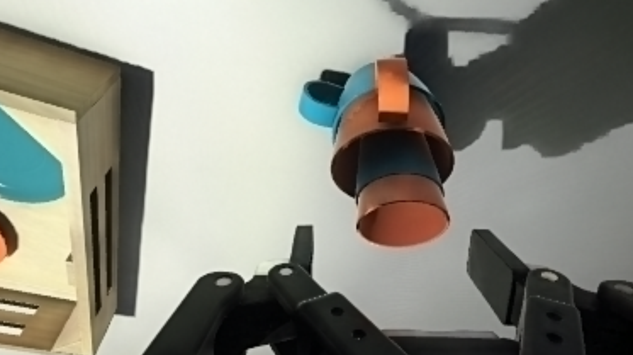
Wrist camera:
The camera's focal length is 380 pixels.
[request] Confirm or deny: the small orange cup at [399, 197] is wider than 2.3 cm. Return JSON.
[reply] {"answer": true}
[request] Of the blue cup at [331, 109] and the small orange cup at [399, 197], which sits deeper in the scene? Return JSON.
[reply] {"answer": "blue cup"}
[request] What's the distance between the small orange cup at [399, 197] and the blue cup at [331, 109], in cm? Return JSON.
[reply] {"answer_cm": 6.2}
